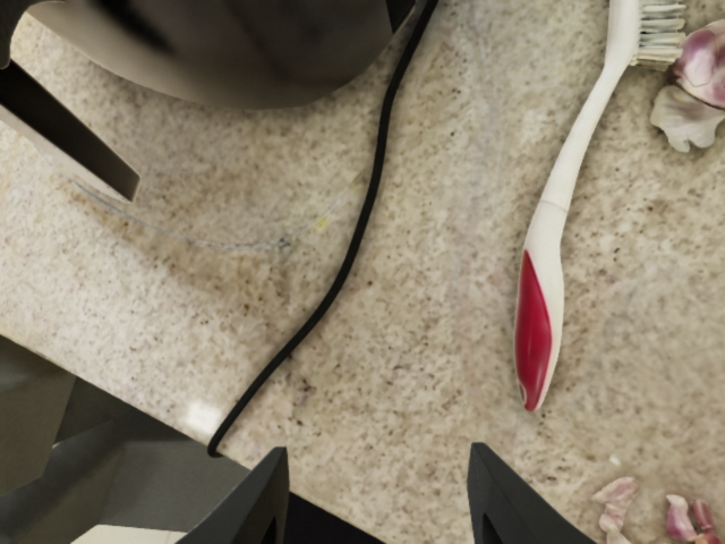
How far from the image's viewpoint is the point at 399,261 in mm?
267

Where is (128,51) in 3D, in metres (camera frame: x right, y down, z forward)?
(-0.116, -0.110, 0.222)

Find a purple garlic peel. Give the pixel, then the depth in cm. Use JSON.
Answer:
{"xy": [679, 515], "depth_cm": 23.0}

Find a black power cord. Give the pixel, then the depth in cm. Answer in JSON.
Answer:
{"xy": [393, 83], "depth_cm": 26.0}

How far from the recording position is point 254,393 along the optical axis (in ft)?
0.931

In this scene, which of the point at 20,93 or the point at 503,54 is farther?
the point at 503,54

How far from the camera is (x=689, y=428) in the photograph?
0.234 meters

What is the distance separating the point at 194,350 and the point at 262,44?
0.196m

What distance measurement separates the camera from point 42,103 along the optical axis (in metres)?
0.199

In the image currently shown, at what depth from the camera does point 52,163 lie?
32.2 centimetres

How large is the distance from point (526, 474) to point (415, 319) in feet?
0.351

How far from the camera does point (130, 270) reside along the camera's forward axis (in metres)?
0.308

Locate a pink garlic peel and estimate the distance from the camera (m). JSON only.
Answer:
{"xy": [620, 489], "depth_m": 0.238}

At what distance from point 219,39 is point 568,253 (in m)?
0.205

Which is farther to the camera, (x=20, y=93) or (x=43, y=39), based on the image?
(x=43, y=39)

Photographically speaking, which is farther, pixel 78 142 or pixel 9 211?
pixel 9 211

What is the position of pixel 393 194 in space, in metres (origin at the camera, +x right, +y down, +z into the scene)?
(0.019, -0.047, 0.267)

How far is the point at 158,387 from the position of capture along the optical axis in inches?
12.00

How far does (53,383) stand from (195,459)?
38.3 cm

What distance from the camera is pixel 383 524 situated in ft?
0.890
